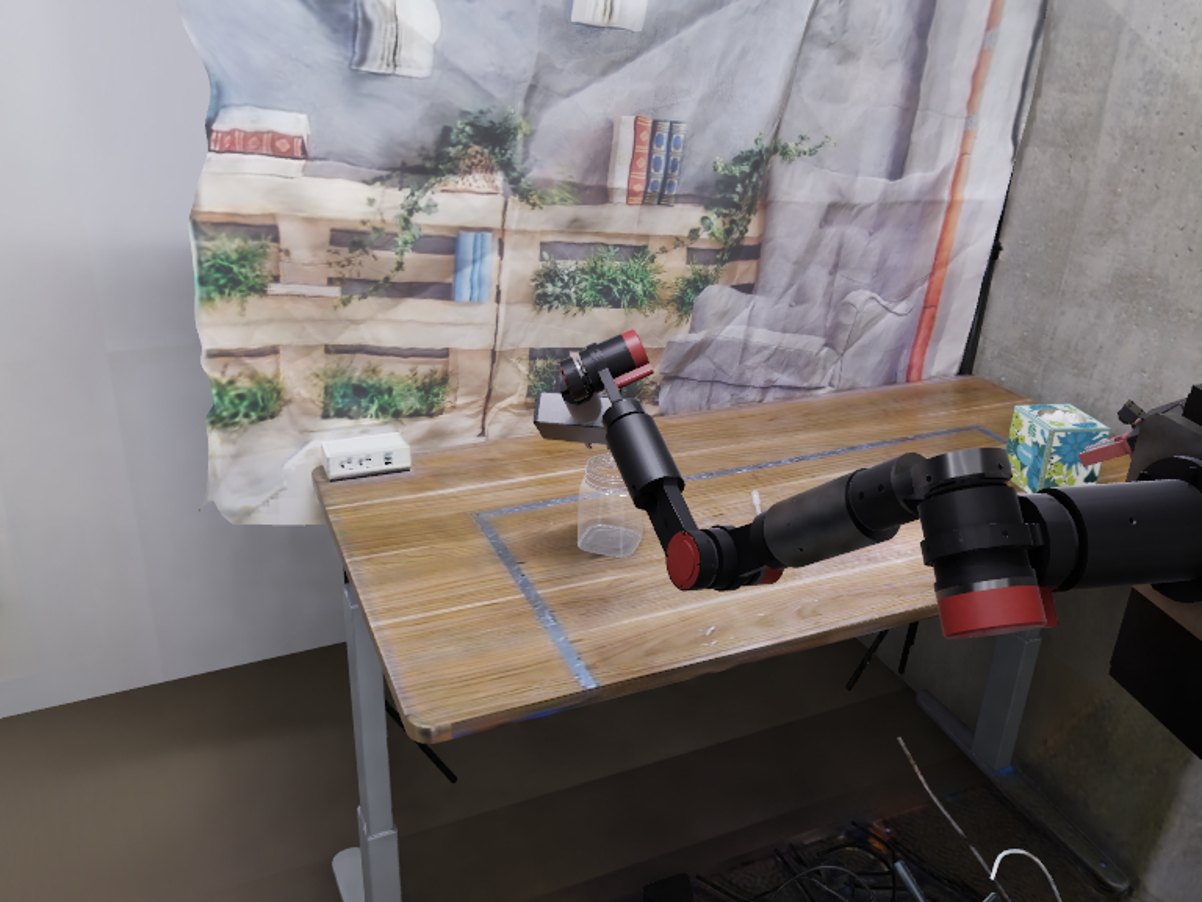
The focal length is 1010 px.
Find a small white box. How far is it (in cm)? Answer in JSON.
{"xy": [387, 458], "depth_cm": 170.3}
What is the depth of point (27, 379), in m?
2.182
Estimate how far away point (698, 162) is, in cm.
179.8
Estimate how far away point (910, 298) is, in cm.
214.4
